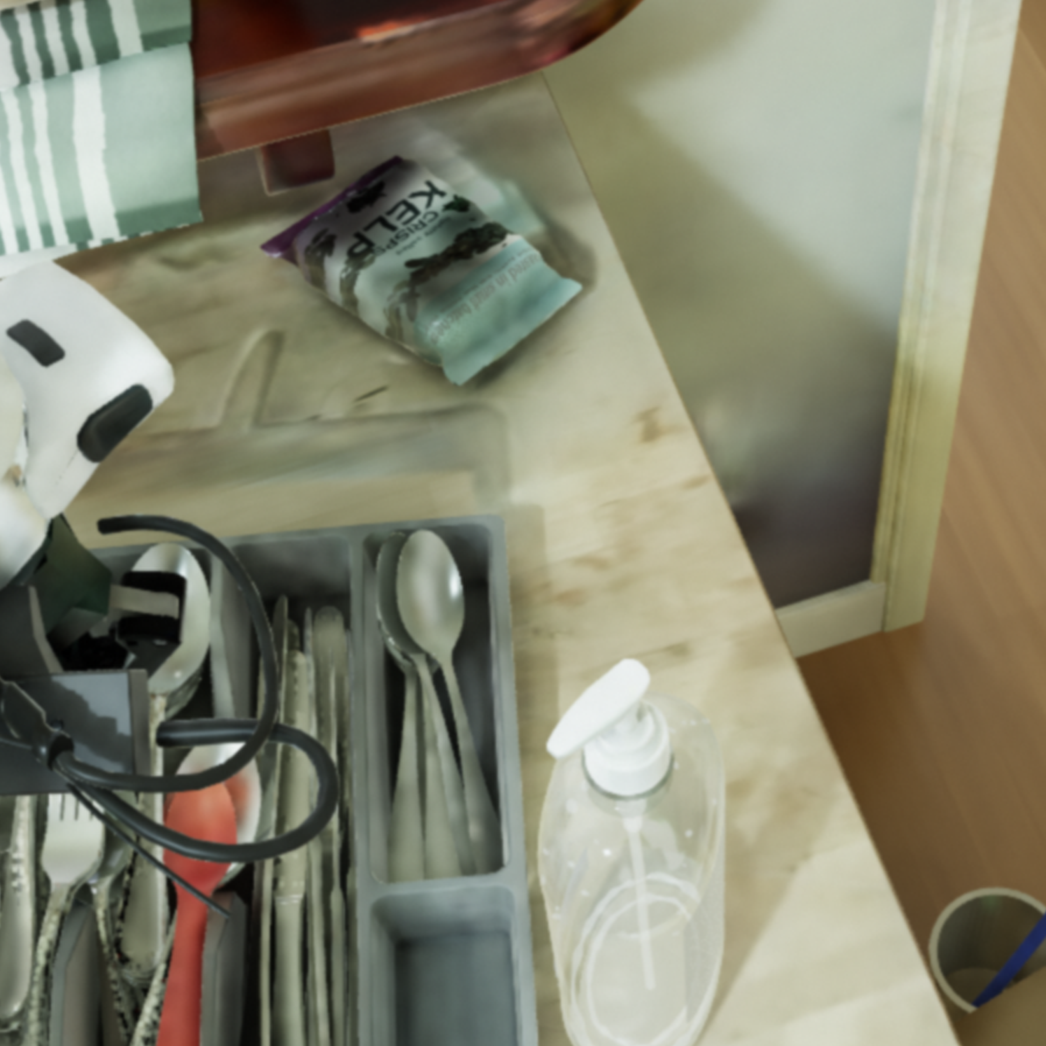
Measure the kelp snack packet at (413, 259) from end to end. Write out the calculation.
Real size ≈ 12.4 cm
Endpoints: (331, 200), (521, 338)
Apparent size = √((521 - 331)² + (338 - 200)²) = 235 px
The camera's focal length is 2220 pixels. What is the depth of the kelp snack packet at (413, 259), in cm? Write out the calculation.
Depth = focal length · real size / apparent size = 2220 · 12.4 / 235 = 117.1 cm
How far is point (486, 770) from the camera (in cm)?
102.4
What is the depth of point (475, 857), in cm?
98.9
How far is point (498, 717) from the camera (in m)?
1.01
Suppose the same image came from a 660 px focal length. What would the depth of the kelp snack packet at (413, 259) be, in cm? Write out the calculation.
Depth = focal length · real size / apparent size = 660 · 12.4 / 235 = 34.8 cm
